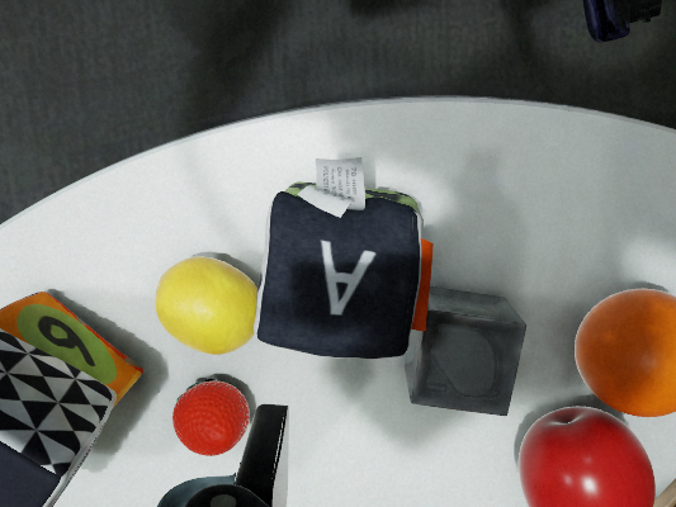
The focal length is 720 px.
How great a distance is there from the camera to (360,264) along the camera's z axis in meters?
0.346

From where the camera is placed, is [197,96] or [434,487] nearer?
[434,487]

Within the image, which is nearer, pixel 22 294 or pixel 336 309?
pixel 336 309

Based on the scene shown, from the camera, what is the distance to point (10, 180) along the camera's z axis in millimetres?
1167

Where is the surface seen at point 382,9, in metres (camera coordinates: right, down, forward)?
(0.068, -0.375, 1.101)

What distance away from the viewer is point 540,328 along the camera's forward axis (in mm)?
437

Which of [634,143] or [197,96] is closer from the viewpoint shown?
[634,143]

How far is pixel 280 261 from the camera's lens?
1.147 feet

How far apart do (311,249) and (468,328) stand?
0.099 m

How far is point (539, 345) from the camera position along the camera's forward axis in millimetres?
439

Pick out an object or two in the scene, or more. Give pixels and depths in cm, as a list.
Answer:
- orange fruit (625,349): 37.3 cm
- yellow lemon (203,302): 38.2 cm
- grey cube (464,360): 38.5 cm
- soft block (345,279): 35.0 cm
- red strawberry (201,410): 41.0 cm

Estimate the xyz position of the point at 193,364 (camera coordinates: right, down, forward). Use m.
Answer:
(-0.089, 0.068, 0.446)

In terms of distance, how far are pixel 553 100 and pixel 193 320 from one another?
35.26 inches

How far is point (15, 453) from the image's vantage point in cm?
28.7

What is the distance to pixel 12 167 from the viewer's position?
1.163m

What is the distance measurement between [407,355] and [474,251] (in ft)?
0.248

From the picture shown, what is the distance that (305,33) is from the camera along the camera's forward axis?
1.111m

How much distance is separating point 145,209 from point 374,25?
773 mm
